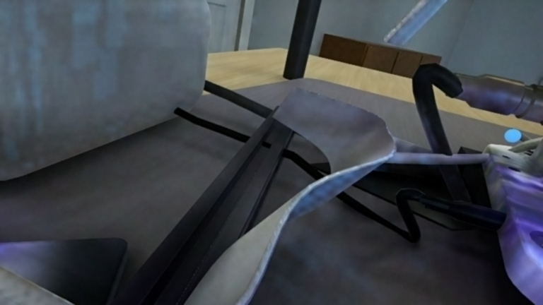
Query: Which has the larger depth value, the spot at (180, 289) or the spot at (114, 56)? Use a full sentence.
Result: Of the spot at (180, 289) and the spot at (114, 56), the one farther from the camera is the spot at (114, 56).
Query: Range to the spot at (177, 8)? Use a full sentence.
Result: The depth at the spot at (177, 8) is 172 millimetres.
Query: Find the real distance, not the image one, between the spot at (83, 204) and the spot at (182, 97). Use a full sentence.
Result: The spot at (83, 204) and the spot at (182, 97) sit about 96 millimetres from each other.
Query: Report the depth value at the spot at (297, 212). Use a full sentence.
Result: In camera coordinates, the spot at (297, 212) has a depth of 110 millimetres.
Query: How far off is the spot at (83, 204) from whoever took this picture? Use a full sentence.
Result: Relative to the camera, the spot at (83, 204) sits at a depth of 127 millimetres.
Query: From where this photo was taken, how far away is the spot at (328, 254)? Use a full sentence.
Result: The estimated depth of the spot at (328, 254) from the camera is 129 millimetres.
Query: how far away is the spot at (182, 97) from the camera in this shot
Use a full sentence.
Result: The photo places the spot at (182, 97) at a depth of 202 millimetres.
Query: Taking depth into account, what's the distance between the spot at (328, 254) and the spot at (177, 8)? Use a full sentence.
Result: distance from the spot at (328, 254) to the spot at (177, 8) is roughly 150 millimetres
